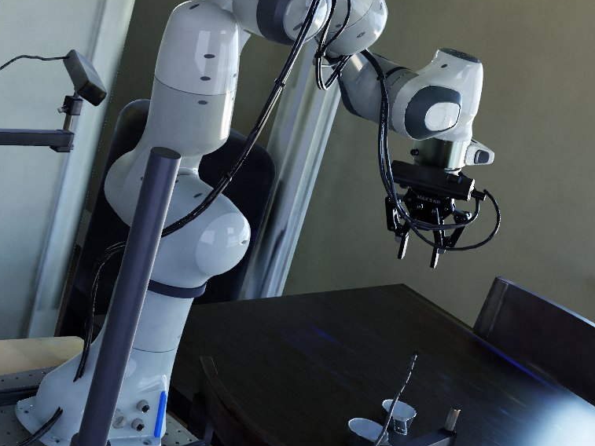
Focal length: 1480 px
[INFO] lens-to-surface at (488, 63) distance: 3.84 m
[INFO] lens-to-surface at (347, 319) distance: 3.12 m
[INFO] lens-to-surface at (235, 179) distance: 3.90 m
[INFO] lens-to-surface at (111, 223) distance: 3.88 m
[INFO] lens-to-surface at (501, 13) distance: 3.80 m
[INFO] lens-to-surface at (128, 146) distance: 3.83 m
[INFO] viewer distance to the surface at (13, 411): 2.12 m
